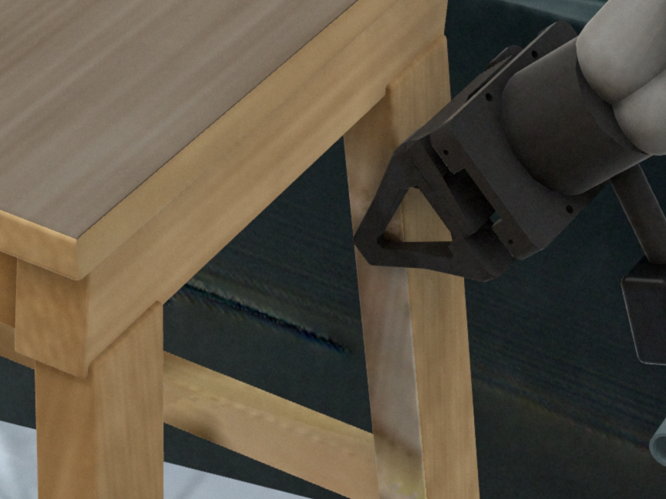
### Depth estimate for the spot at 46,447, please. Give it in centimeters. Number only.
108.5

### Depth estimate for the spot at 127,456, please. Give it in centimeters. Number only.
109.7

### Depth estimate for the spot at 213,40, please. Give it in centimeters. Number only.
112.8

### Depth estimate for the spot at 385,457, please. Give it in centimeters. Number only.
136.5

